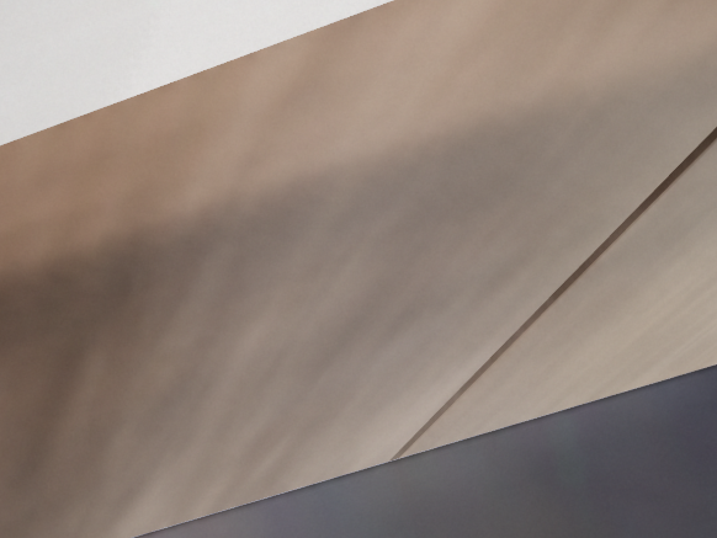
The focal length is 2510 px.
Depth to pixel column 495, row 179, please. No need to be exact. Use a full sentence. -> In this image, the depth of pixel column 495, row 179 is roughly 0.39 m.
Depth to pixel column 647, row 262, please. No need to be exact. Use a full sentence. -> In this image, the depth of pixel column 647, row 262 is roughly 0.56 m.
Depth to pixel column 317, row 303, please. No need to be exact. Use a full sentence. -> In this image, the depth of pixel column 317, row 303 is roughly 0.43 m.
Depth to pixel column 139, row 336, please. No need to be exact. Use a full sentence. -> In this image, the depth of pixel column 139, row 336 is roughly 0.39 m.
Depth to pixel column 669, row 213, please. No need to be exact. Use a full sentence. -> In this image, the depth of pixel column 669, row 213 is roughly 0.51 m.
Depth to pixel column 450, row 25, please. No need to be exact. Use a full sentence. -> In this image, the depth of pixel column 450, row 25 is roughly 0.30 m.
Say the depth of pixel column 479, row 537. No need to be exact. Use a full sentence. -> The z-distance from the camera to pixel column 479, row 537 is 0.19 m.
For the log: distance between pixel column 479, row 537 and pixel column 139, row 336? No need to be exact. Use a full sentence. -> The real-world distance between pixel column 479, row 537 and pixel column 139, row 336 is approximately 0.20 m.
